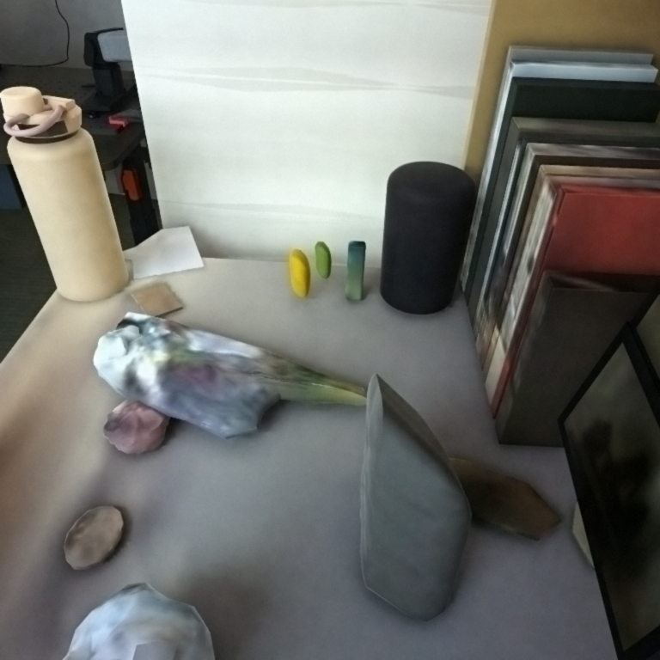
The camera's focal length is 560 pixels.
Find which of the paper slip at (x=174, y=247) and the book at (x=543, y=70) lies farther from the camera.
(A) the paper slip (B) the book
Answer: (A) the paper slip
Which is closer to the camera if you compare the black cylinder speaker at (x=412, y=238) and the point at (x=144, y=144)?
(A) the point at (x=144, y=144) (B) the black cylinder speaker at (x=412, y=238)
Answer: (B) the black cylinder speaker at (x=412, y=238)
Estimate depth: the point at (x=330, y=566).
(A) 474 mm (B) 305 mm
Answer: (A) 474 mm
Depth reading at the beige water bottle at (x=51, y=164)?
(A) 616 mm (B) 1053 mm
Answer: (A) 616 mm
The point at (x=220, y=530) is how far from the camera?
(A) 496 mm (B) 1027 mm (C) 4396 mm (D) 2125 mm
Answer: (A) 496 mm
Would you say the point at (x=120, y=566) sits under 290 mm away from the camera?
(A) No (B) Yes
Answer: (A) No
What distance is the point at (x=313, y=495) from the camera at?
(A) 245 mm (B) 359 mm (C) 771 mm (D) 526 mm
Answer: (D) 526 mm
